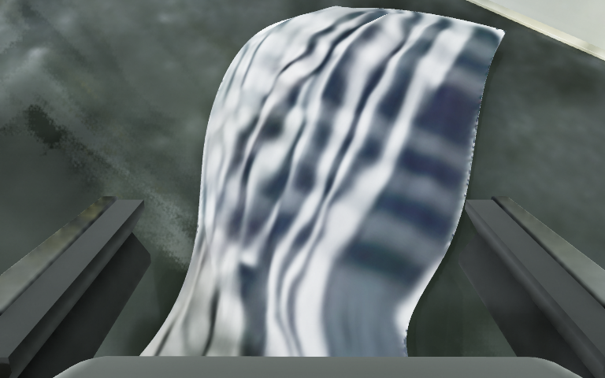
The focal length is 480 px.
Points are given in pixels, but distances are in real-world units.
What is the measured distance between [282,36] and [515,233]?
120 mm

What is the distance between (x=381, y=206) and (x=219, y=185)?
56 mm

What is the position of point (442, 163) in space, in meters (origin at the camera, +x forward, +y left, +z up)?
(0.157, -0.045, 0.008)

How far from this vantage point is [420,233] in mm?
147

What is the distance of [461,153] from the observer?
16.1 centimetres

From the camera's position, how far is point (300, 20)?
19.7 centimetres

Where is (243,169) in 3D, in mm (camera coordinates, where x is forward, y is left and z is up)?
(166, 20, 7)

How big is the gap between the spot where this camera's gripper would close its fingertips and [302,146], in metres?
0.021

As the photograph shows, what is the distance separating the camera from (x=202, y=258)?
0.159 metres

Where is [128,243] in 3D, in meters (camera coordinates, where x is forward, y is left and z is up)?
(0.135, 0.049, -0.015)

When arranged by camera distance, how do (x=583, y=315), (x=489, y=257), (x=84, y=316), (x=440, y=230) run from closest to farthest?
(x=583, y=315)
(x=84, y=316)
(x=489, y=257)
(x=440, y=230)

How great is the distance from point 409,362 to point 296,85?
0.165 m

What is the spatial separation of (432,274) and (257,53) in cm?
10.7

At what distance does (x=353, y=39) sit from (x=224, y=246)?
90mm

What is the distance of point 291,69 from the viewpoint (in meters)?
0.181

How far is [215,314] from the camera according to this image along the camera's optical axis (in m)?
0.147

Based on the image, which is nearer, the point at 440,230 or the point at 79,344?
the point at 79,344

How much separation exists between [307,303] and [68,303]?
6.6 cm

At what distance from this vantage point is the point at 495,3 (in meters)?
0.214

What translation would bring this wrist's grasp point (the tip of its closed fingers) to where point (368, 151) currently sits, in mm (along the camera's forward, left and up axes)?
(0, -21, 18)

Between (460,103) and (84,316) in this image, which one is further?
(460,103)

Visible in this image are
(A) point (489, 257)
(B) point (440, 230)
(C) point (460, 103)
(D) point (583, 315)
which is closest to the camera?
(D) point (583, 315)

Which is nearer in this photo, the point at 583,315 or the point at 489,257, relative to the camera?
the point at 583,315

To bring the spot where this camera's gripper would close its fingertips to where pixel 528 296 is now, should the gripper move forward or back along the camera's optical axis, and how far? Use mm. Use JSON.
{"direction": "back", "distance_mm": 49}

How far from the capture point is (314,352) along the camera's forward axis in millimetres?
133

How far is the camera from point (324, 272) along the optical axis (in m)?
0.141

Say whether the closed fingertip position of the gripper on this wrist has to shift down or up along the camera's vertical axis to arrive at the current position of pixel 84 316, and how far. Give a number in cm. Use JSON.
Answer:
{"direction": "down", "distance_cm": 2.2}
